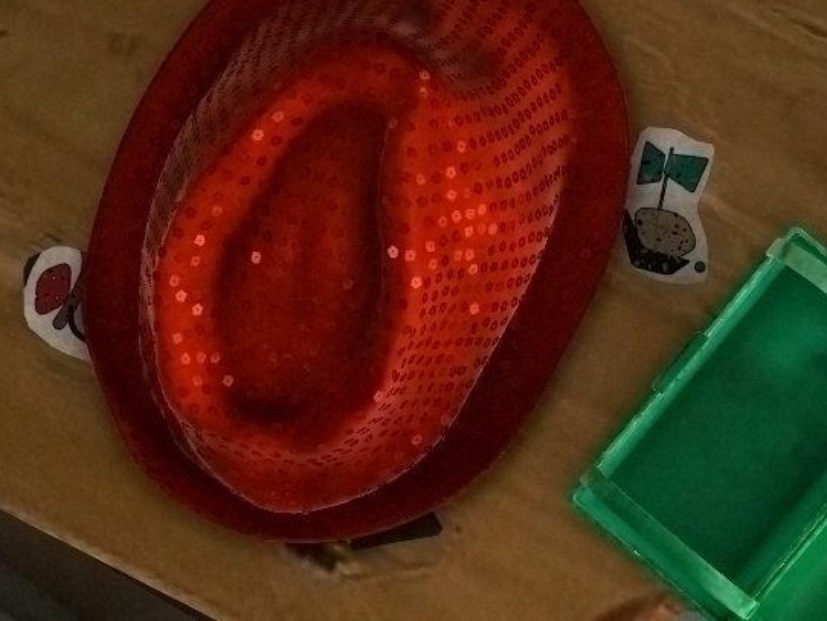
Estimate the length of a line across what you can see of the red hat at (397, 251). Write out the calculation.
Physical size ~ 20.5 cm
Edge pixels: (131, 118), (571, 338)
Size in the image = sqrt((571 - 131)**2 + (338 - 118)**2) = 492 px
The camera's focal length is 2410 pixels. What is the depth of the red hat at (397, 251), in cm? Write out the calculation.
Depth = focal length * physical size / size in the image = 2410 * 20.5 / 492 = 100.4 cm
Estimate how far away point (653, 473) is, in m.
0.968
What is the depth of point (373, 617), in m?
0.979
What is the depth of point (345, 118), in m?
0.906
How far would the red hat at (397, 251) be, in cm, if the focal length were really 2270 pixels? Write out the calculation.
Depth = focal length * physical size / size in the image = 2270 * 20.5 / 492 = 94.6 cm
